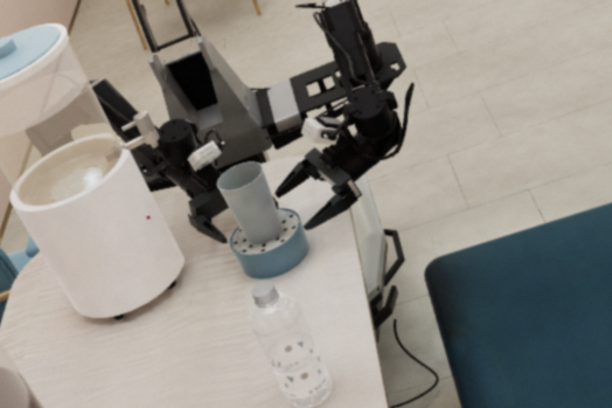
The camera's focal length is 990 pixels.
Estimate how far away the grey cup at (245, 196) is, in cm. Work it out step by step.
Physical size ~ 12.9 cm
Edge pixels: (235, 164), (262, 244)
Size in pixels = sqrt((262 - 235)**2 + (244 - 164)**2) = 84 px
Depth = focal length * physical size / size in pixels = 990 * 12.9 / 84 = 152.0 cm
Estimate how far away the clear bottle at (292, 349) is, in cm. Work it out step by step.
Physical size ~ 6.0 cm
Edge pixels: (269, 361), (312, 340)
Size in pixels = sqrt((312 - 269)**2 + (361 - 340)**2) = 48 px
Depth = focal length * physical size / size in pixels = 990 * 6.0 / 48 = 123.8 cm
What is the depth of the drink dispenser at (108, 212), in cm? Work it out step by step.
Physical size ~ 40.3 cm
Edge pixels: (35, 72), (153, 299)
Size in pixels = sqrt((153 - 35)**2 + (299 - 72)**2) = 256 px
Depth = focal length * physical size / size in pixels = 990 * 40.3 / 256 = 155.8 cm
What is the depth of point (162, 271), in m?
1.586
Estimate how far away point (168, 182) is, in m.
2.166
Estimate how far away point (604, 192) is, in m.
2.588
